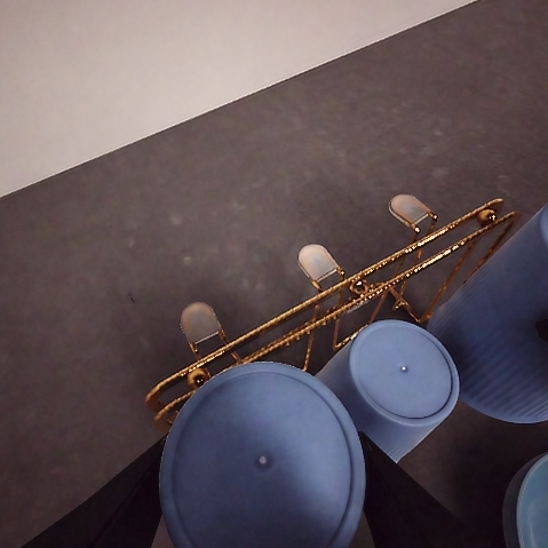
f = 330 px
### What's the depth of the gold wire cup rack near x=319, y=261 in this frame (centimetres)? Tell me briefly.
Looks like 21.3 cm.

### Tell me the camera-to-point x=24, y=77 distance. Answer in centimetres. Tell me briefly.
Somewhere near 40.7 cm.

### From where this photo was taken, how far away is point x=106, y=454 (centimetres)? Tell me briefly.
The depth is 29.1 cm.

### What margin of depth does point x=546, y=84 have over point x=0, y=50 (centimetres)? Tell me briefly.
Depth difference is 17.3 cm.

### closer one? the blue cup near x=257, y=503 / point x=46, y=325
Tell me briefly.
The blue cup near x=257, y=503 is in front.

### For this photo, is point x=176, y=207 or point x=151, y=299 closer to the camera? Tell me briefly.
I'd say point x=151, y=299.

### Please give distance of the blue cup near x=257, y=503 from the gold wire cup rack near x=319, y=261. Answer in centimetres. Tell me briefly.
~14.9 cm

